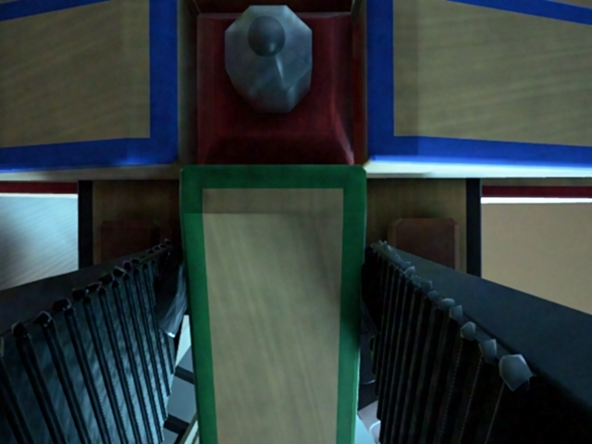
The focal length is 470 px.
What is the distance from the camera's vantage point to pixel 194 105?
95mm

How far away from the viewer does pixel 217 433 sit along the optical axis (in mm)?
93

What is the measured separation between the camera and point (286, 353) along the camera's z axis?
8.7 cm

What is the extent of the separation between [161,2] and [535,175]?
85 millimetres

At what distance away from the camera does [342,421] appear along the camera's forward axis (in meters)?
0.092

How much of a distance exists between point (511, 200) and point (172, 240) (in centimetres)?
11.9

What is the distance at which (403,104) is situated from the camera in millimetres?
79

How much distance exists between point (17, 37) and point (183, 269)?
52mm

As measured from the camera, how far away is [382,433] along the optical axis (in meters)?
0.079

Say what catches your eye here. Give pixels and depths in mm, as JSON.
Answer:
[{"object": "green-edged wooden block", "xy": [258, 236], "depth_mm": 80}]

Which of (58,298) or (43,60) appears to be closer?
(58,298)

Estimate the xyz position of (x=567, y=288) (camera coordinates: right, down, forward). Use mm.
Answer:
(470, 114, 817)

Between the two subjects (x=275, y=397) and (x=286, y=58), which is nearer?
(x=286, y=58)

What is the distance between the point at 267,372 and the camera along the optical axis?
88 millimetres

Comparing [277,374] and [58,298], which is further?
[277,374]

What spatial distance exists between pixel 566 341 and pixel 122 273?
0.170 ft

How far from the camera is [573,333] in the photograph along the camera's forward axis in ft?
0.132

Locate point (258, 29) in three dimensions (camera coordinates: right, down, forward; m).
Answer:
(-0.005, -0.026, 0.063)
